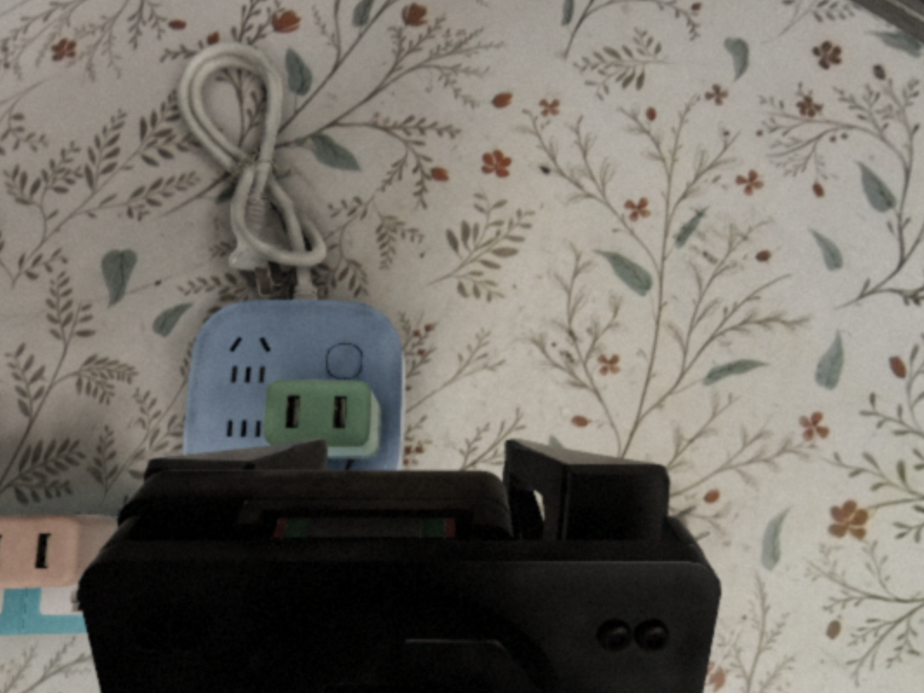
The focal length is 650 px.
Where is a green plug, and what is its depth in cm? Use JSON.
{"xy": [311, 401], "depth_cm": 24.7}
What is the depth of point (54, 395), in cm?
32.7
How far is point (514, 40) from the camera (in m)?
0.37
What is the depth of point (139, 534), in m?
0.11
